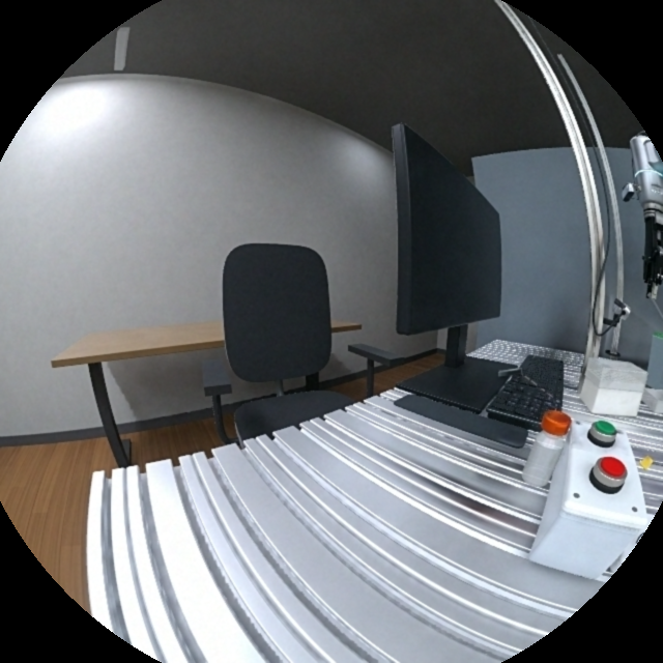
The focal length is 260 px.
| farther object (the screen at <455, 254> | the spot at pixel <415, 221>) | The screen at <455, 254>. |
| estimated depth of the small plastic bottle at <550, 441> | 15.6 cm. |
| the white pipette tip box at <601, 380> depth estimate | 24.3 cm. |
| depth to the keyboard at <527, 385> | 36.8 cm. |
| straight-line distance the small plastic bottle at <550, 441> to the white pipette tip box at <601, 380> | 25.4 cm. |
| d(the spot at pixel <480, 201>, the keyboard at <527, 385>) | 43.5 cm. |
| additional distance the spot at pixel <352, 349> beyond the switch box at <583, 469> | 94.0 cm. |
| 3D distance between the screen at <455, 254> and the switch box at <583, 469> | 39.4 cm. |
